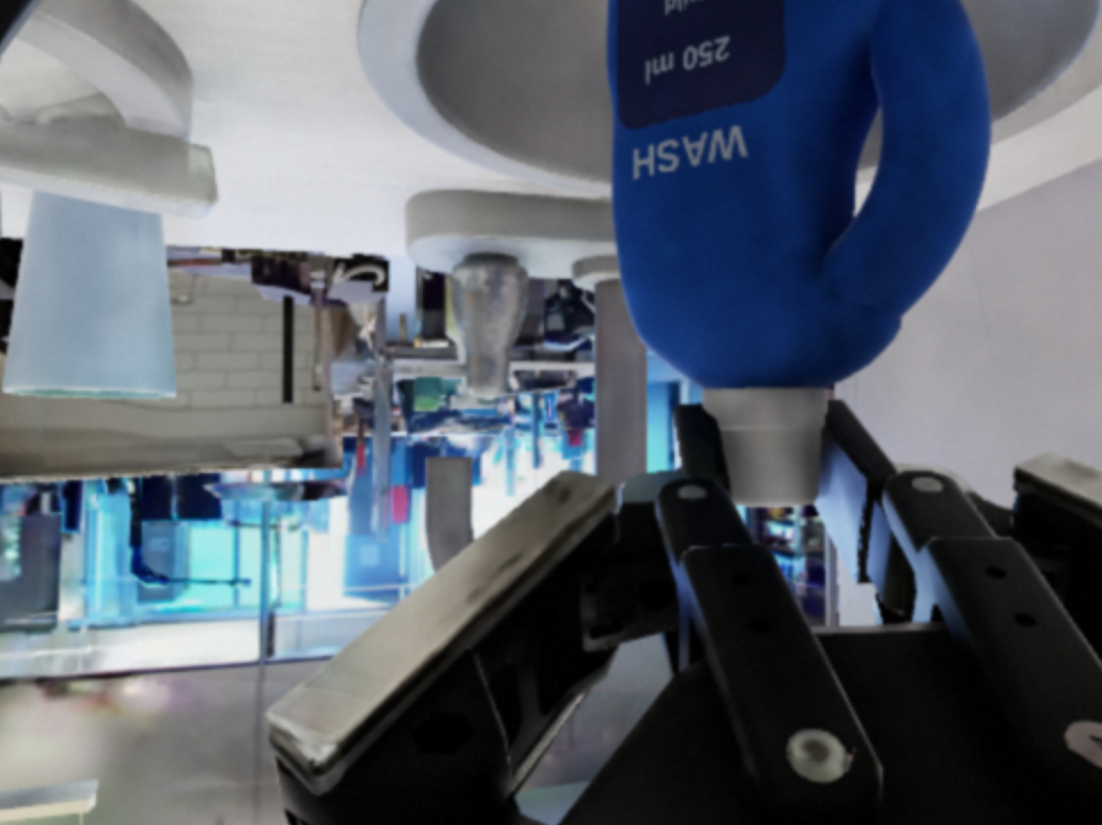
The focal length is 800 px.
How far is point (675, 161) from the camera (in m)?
0.157
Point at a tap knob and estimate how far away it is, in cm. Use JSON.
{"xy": [485, 323], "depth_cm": 27.7}
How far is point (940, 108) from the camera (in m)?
0.135
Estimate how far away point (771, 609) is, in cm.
9.1
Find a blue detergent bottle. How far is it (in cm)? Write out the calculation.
Pixel: (753, 60)
Opposite edges: (613, 133), (991, 119)
Apparent span = sqrt((991 - 613)**2 + (133 - 119)**2) = 378 px
Physical span ~ 7.1 cm
Distance from the camera = focal length * physical span / apparent span = 800 * 7.1 / 378 = 15.0 cm
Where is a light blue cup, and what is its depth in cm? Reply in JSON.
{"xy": [90, 316], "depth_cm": 24.8}
